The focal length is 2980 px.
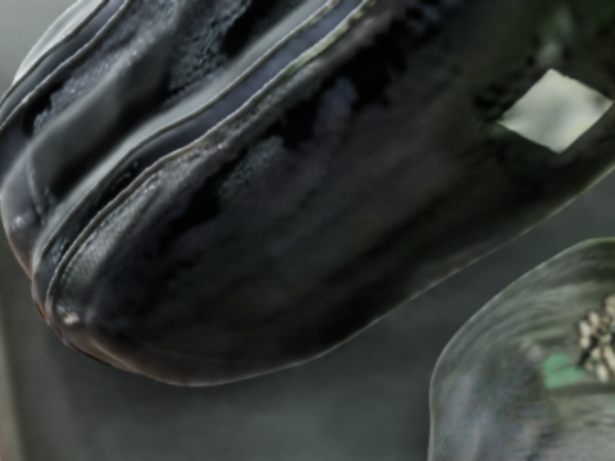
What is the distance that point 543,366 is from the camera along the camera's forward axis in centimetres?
211.0

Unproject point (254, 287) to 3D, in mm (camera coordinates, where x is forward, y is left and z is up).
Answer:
(2191, 39, -42)

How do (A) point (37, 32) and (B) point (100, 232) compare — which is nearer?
(B) point (100, 232)

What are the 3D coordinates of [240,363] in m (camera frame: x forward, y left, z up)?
(2.271, 0.051, -0.101)

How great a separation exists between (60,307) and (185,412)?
15.3 cm

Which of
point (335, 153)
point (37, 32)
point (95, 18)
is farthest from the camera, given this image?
point (37, 32)

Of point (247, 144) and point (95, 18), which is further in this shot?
point (95, 18)

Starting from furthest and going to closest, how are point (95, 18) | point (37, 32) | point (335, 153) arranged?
point (37, 32), point (95, 18), point (335, 153)

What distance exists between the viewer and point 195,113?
2183mm

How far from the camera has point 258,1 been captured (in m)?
2.189

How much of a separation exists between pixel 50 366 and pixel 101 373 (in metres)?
0.042

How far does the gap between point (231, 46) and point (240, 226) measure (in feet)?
0.452

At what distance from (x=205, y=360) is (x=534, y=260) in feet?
1.032

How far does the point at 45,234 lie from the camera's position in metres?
2.255

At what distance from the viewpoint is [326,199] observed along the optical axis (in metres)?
2.148

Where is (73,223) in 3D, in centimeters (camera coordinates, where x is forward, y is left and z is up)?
(222.3, 17.5, 0.5)

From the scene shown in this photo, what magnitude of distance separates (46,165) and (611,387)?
0.479 metres

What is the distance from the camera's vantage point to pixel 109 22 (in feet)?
7.489

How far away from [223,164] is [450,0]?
20.8cm

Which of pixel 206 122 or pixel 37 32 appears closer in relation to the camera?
pixel 206 122

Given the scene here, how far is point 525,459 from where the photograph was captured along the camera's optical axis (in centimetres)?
208.3

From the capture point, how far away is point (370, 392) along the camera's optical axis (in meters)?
2.337

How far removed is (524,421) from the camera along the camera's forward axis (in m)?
2.095
